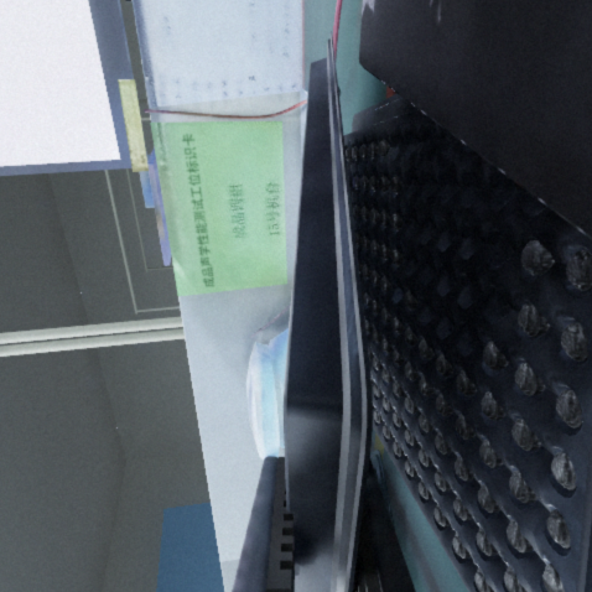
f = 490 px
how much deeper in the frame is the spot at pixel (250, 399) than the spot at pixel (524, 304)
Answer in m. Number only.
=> 0.499
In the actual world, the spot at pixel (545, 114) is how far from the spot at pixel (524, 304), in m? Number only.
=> 0.062
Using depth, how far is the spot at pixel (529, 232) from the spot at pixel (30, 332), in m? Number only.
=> 1.287
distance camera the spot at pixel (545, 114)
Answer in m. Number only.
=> 0.100
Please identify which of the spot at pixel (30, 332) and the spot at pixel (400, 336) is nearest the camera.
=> spot at pixel (400, 336)
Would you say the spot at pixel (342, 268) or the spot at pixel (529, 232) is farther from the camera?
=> spot at pixel (529, 232)
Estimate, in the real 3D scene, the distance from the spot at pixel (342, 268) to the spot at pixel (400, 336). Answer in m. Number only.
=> 0.173
